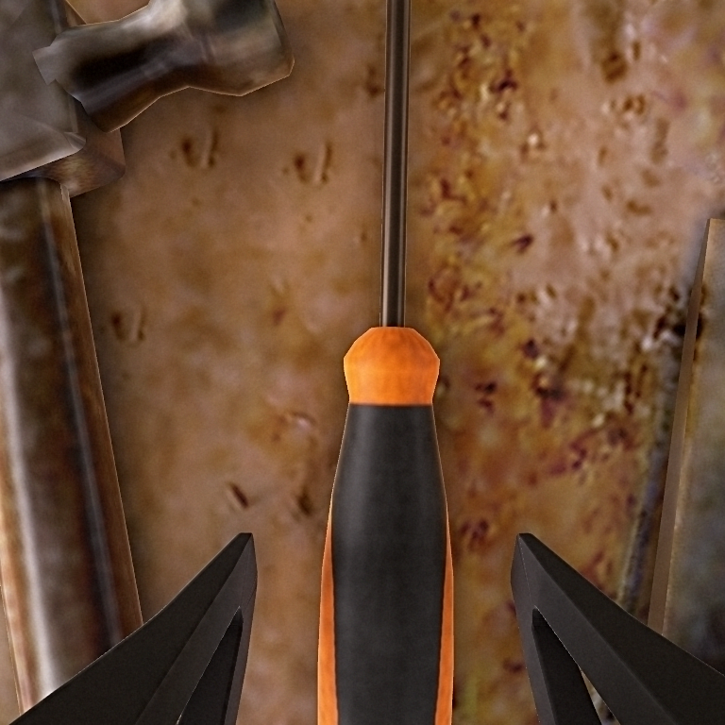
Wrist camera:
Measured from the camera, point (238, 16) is 0.108 meters away.
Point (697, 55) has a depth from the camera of 0.134 meters.
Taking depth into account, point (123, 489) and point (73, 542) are 0.021 meters apart.
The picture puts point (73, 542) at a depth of 0.117 meters.
